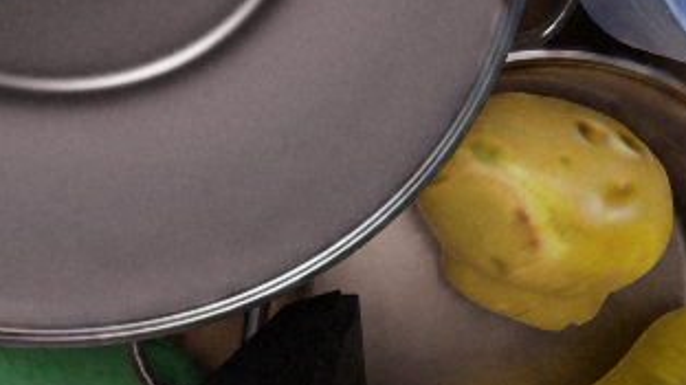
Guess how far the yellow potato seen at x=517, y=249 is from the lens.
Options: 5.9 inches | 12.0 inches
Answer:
5.9 inches
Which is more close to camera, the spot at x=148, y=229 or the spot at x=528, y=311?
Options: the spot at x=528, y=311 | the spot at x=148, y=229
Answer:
the spot at x=148, y=229
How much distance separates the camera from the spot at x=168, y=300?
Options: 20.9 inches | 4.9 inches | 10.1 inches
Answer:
4.9 inches
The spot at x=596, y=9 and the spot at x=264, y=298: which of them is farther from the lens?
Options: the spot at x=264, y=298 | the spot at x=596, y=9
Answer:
the spot at x=596, y=9
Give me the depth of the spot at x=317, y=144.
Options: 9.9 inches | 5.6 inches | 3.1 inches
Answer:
5.6 inches
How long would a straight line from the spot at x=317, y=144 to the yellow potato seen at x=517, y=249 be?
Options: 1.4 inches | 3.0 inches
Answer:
1.4 inches
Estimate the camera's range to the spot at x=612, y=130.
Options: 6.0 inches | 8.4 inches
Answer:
6.0 inches
